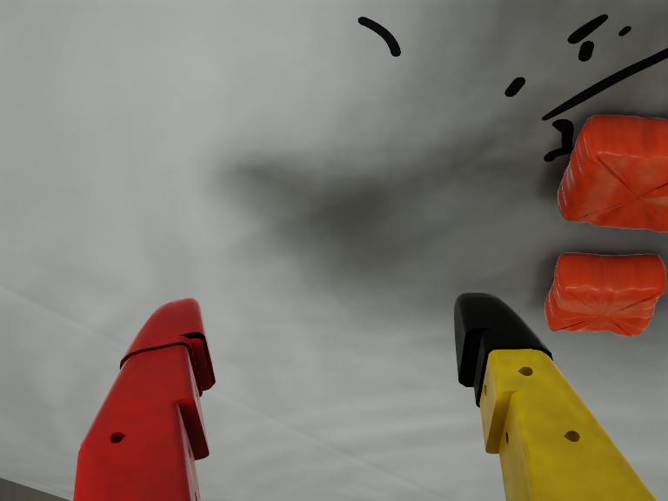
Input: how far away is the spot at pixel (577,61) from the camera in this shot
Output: 11.8 centimeters from the camera.
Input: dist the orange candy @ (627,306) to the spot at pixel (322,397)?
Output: It's about 10.4 centimeters.
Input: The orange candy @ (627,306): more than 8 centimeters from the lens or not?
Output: yep
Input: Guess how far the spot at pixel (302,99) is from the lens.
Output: It's about 13.1 centimeters away.
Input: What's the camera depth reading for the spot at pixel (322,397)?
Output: Around 23.4 centimeters.
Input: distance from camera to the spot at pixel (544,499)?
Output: The spot at pixel (544,499) sits about 8.2 centimeters away.
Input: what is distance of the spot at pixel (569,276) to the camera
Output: The spot at pixel (569,276) sits about 15.4 centimeters away.
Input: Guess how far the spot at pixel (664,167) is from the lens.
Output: 12.2 centimeters or so.
